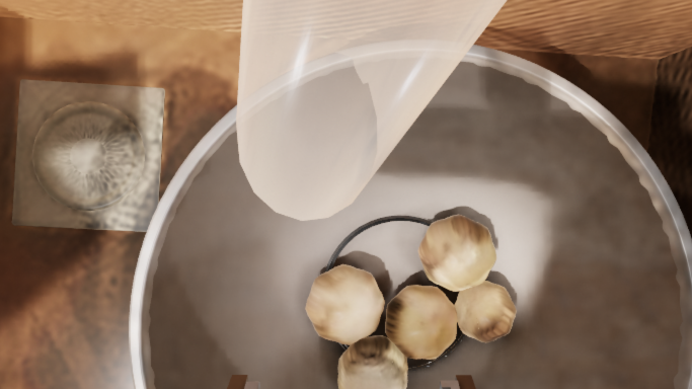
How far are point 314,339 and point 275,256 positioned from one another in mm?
62

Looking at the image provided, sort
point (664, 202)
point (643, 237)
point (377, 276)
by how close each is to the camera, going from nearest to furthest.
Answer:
1. point (664, 202)
2. point (643, 237)
3. point (377, 276)

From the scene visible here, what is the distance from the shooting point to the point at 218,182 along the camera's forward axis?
260mm

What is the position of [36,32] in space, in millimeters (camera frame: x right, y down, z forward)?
(-206, -108, 334)

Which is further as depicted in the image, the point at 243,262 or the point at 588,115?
the point at 243,262

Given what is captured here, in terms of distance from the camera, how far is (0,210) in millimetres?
331

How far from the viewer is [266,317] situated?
30.8 centimetres

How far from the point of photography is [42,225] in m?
0.33

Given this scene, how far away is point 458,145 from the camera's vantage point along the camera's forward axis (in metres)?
0.30

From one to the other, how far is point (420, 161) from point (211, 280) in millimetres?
146

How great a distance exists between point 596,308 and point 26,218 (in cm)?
36.8

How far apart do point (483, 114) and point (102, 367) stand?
29.6cm

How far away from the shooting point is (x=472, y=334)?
0.30m

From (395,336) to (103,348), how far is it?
0.644ft

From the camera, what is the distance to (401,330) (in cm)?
29.7

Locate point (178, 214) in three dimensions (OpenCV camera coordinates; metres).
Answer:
(-0.082, 0.010, 0.243)

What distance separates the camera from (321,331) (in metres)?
0.30

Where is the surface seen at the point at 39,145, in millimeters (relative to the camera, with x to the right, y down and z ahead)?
(-204, -32, 330)

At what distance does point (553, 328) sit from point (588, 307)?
0.03m

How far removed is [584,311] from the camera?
0.29 meters

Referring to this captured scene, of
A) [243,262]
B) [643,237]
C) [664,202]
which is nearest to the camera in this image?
[664,202]

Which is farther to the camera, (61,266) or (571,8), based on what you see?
(61,266)
